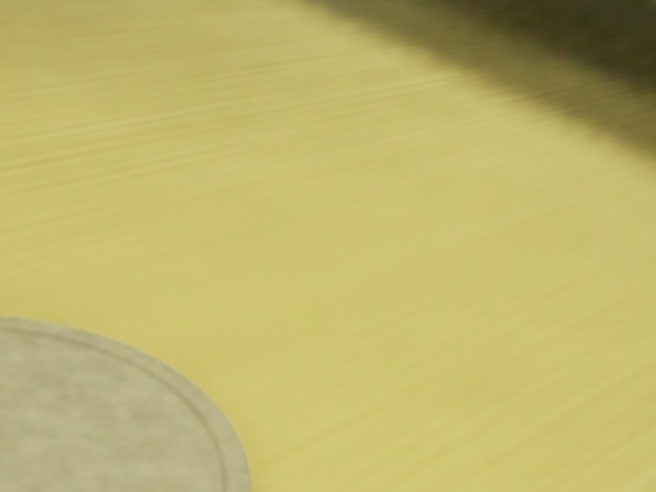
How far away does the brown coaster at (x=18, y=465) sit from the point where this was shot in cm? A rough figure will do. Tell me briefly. Estimated at 19 centimeters.
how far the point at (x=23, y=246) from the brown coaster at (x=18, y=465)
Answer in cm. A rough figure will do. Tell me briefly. Best guess: 8 centimeters.
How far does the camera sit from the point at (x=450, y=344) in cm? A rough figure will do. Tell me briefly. 25 centimeters.
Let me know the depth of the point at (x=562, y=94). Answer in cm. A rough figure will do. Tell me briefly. 43 centimeters.
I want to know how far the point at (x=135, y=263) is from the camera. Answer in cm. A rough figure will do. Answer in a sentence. That's 26 centimeters.
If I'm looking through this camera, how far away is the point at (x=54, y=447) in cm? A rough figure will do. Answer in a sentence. It's 19 centimeters away.
